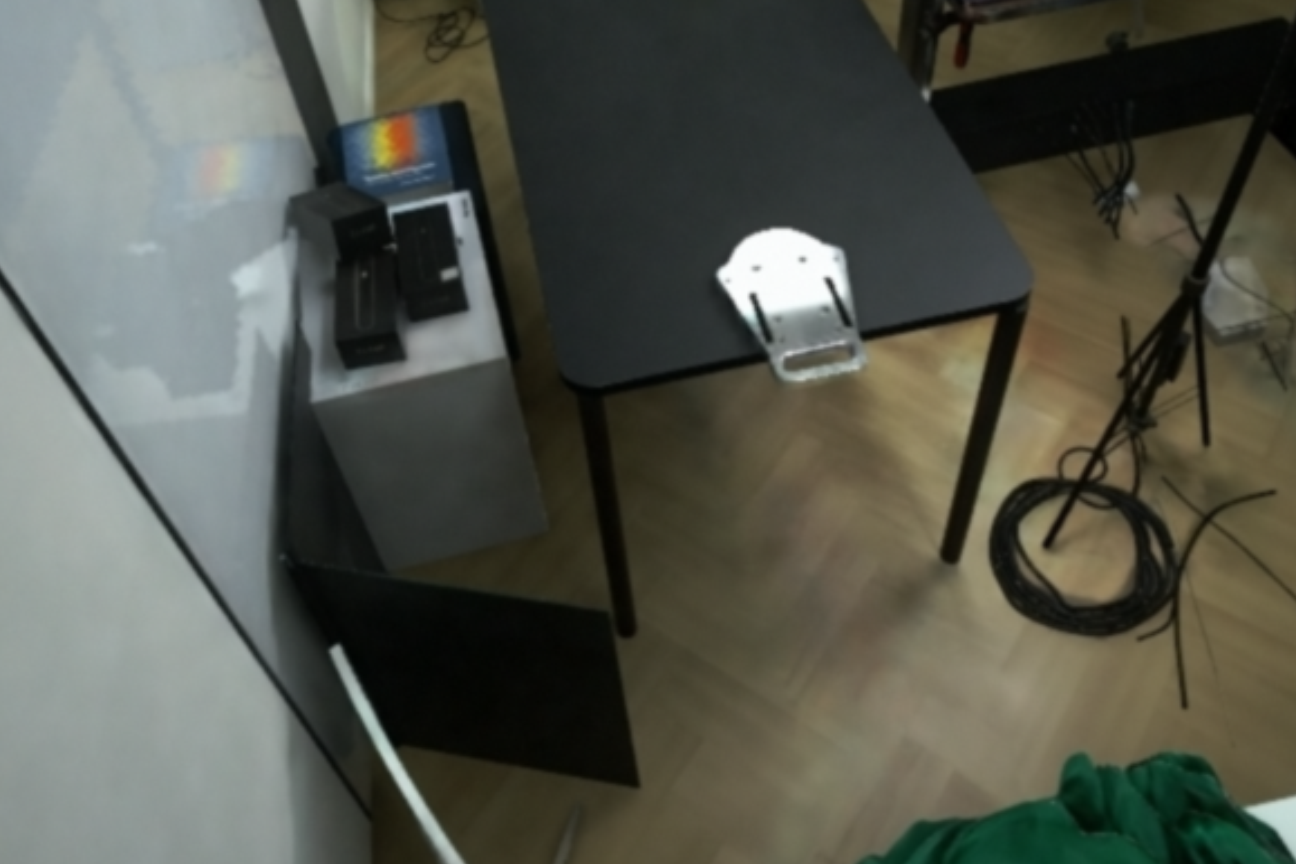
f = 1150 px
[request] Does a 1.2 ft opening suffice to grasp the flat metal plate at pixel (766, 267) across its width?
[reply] Yes
